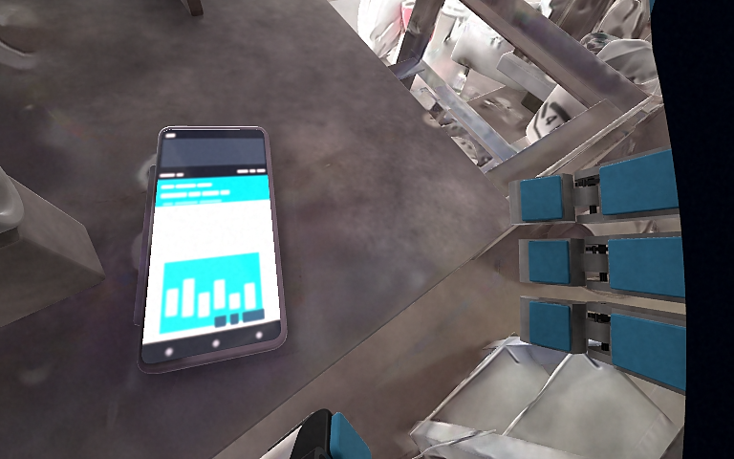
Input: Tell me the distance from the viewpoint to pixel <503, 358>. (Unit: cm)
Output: I'd say 84.3 cm.
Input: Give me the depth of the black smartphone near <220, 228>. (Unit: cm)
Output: 18.4 cm.
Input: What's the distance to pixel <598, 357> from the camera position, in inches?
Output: About 5.3 in.
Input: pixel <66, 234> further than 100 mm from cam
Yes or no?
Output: Yes
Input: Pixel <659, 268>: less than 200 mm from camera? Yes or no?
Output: Yes
